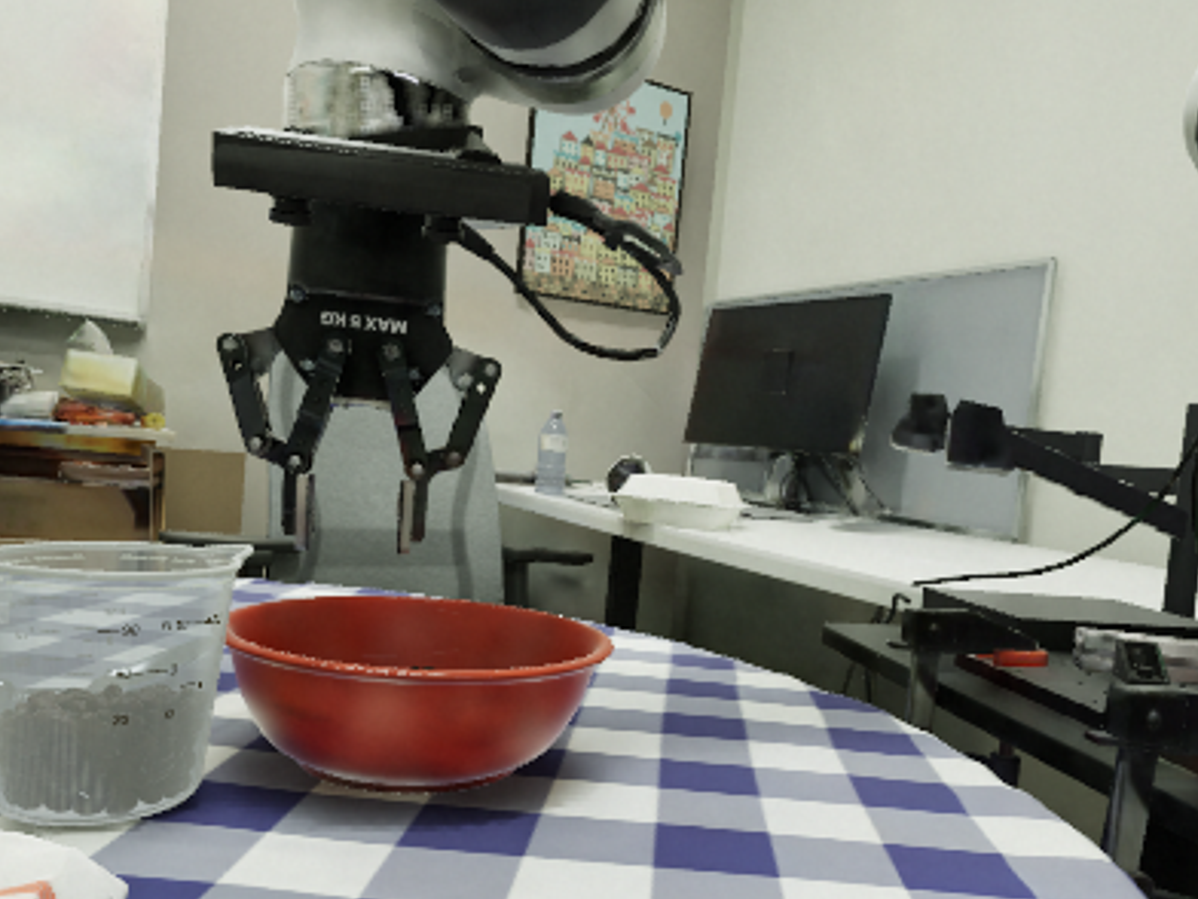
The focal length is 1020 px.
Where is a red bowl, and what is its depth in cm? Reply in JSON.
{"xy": [304, 677], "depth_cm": 35.9}
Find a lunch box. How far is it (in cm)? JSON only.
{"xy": [698, 496], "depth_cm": 159.8}
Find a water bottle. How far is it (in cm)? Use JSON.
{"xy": [548, 444], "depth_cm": 210.4}
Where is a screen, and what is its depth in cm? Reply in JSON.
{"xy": [780, 383], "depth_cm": 233.7}
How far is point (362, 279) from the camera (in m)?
0.470
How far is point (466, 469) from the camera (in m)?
2.054
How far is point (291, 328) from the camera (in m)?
0.489
